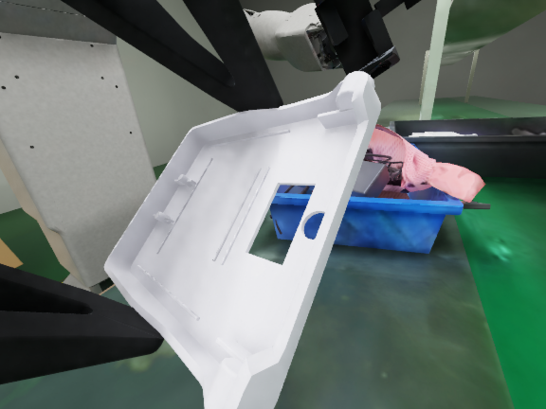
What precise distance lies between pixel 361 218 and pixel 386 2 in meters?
0.310

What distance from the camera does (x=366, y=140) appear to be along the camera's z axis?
2.02 inches

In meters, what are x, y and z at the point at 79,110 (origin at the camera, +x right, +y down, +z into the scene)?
(-0.299, -0.146, 0.402)

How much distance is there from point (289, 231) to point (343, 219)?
0.070 metres

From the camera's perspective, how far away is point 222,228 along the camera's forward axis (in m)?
0.072

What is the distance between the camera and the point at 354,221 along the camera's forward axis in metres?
0.270

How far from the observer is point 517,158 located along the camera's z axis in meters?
0.422

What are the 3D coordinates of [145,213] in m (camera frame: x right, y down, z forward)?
(-0.051, 0.004, 0.104)

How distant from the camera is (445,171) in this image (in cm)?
24.1

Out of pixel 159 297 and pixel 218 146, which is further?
pixel 218 146

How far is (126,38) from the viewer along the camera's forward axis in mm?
79

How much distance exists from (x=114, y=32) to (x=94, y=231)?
1.514ft

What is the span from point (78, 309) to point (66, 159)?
0.452 meters

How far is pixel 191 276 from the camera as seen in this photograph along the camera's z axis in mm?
70

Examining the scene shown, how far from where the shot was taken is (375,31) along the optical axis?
0.321 m

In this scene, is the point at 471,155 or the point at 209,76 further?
the point at 471,155

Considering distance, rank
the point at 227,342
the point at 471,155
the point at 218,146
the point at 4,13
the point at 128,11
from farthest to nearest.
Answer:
1. the point at 471,155
2. the point at 4,13
3. the point at 218,146
4. the point at 128,11
5. the point at 227,342
